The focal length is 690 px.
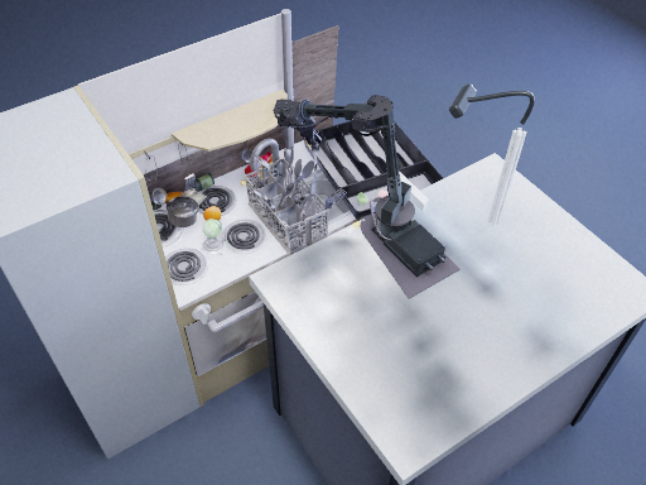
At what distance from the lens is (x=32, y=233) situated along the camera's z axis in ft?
4.522

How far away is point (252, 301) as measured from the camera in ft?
6.567

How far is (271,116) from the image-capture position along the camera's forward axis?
1957 millimetres

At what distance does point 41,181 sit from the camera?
144.0 centimetres

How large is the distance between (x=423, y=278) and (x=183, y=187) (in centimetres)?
79.7

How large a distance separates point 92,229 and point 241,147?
0.730 m

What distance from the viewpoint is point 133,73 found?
1.717m

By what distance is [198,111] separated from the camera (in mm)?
1915

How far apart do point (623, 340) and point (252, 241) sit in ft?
3.366

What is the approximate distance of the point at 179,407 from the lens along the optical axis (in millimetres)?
2146

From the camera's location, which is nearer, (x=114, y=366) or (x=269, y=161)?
(x=114, y=366)

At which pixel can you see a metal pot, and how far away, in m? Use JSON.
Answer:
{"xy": [183, 220], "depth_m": 1.956}

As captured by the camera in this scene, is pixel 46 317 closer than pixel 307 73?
Yes

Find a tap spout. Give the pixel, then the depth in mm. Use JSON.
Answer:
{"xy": [252, 159], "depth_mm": 1964}

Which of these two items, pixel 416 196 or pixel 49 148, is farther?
pixel 416 196

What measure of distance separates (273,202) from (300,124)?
287 mm

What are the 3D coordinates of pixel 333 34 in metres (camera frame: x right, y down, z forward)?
(0.031, -0.604, 2.016)

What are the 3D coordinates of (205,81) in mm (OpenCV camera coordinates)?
(-317, -432, 1859)

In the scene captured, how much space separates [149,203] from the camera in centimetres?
150.9
